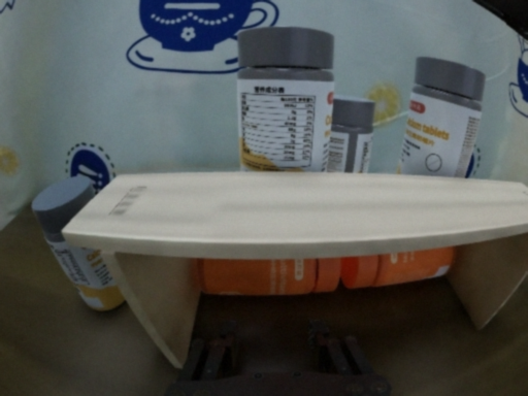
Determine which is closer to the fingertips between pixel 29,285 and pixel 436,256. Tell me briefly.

The closer one is pixel 436,256.

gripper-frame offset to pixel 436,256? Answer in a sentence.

Move the gripper 14.4 cm right, 3.3 cm up and 2.9 cm forward.

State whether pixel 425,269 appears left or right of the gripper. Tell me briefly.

Hmm, right.

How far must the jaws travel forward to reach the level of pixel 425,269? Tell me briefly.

About 3.1 cm along the axis.

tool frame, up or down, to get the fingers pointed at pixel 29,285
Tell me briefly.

Move the gripper down.

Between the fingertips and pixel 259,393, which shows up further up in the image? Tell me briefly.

The fingertips are further up in the image.

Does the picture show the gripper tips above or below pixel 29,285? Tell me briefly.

The gripper tips appear below pixel 29,285 in the picture.

